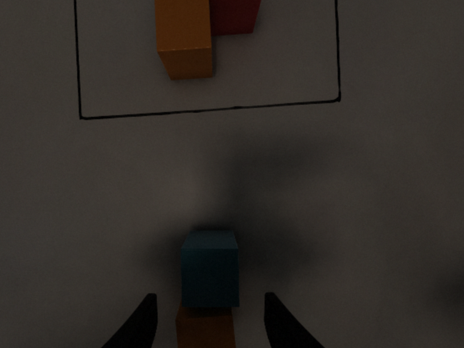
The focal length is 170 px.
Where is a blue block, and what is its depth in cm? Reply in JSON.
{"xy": [207, 260], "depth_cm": 12.1}
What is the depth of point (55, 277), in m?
0.164
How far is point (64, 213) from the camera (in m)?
0.165
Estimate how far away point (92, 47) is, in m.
0.169
